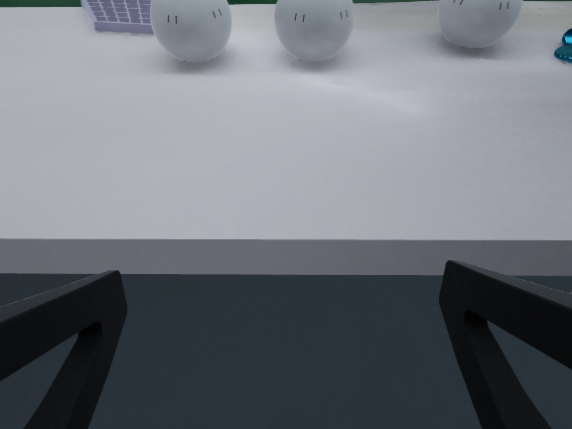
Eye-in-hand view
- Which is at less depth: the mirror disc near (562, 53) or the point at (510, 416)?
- the point at (510, 416)
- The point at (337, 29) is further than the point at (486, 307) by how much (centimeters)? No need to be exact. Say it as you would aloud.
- twenty-one centimetres
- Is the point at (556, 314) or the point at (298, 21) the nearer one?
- the point at (556, 314)
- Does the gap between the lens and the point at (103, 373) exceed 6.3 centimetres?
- yes
